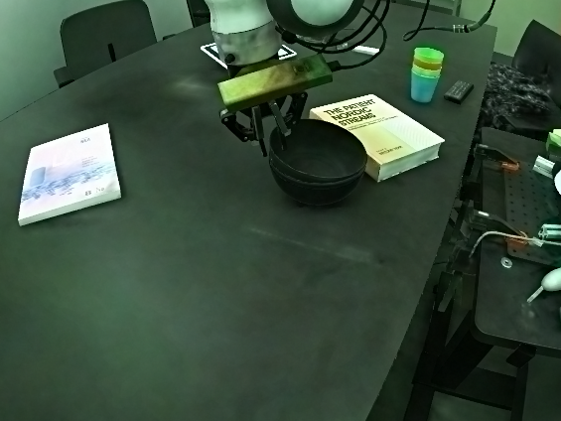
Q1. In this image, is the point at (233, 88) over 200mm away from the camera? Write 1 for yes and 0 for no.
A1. 1

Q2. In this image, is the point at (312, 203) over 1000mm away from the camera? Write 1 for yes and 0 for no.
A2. 0

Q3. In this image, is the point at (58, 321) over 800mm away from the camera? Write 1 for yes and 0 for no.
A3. 0

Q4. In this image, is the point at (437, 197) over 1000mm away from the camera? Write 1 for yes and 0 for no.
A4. 0

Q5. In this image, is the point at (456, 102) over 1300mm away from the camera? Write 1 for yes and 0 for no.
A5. 0

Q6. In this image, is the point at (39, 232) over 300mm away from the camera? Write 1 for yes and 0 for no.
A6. 1

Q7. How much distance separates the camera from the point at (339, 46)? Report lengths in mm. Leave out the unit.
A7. 1254

